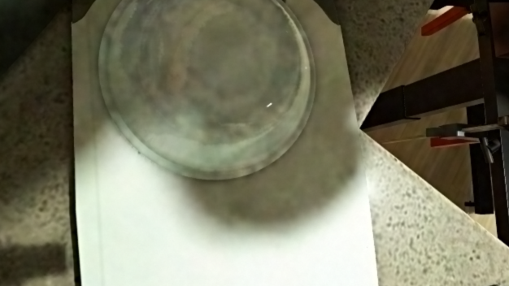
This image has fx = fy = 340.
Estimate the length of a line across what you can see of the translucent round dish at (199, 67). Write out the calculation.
Physical span ≈ 17.6 cm
Edges: (98, 72), (315, 72)
Span in pixels = 315 - 98 = 217 px
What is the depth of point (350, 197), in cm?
30.2
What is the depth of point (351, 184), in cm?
30.4
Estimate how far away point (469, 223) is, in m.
0.340
